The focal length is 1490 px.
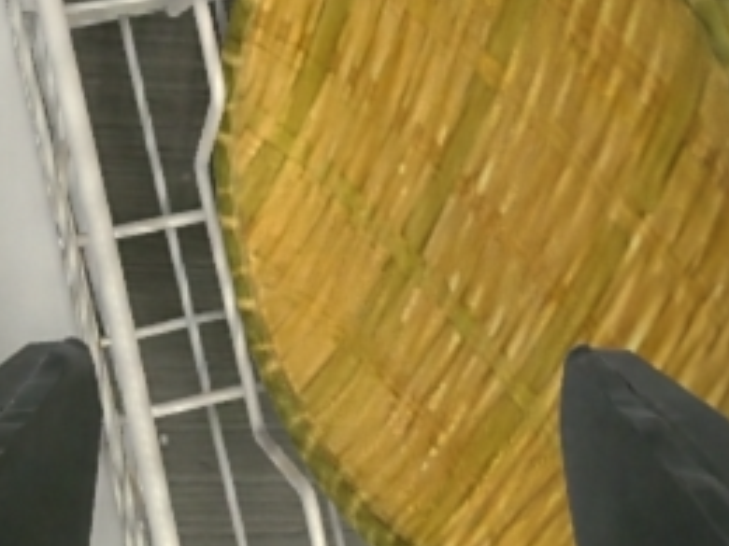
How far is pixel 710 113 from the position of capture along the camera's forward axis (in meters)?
0.267

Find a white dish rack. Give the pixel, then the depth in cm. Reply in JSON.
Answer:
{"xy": [26, 278], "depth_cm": 18.6}

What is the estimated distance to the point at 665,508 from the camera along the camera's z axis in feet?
0.360

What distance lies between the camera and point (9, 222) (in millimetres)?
186

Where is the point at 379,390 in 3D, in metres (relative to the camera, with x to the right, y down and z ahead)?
(0.004, 0.029, 0.365)

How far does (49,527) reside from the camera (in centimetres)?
12.7

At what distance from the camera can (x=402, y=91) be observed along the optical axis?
1.117ft

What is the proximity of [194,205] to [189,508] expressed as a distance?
0.296 feet

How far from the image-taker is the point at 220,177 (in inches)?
14.93

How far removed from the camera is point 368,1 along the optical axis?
1.108 ft

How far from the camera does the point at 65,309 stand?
18.6 cm

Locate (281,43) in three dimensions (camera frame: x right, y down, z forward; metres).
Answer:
(-0.020, -0.055, 0.358)
